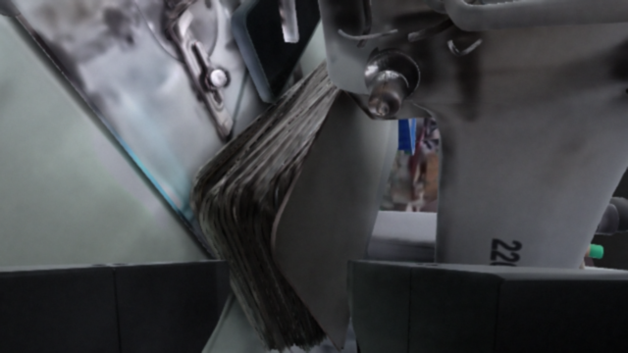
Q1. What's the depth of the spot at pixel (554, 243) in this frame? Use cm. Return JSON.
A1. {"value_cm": 18.2}

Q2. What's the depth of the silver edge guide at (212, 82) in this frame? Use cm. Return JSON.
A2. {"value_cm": 20.3}

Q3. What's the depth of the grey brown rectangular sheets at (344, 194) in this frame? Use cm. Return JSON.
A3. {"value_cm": 20.5}

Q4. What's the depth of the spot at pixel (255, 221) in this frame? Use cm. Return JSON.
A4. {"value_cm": 17.6}

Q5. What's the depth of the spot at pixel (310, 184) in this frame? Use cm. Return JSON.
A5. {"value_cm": 15.3}

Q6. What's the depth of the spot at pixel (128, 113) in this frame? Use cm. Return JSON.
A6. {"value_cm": 15.8}

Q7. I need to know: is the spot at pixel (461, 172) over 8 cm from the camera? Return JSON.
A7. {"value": true}

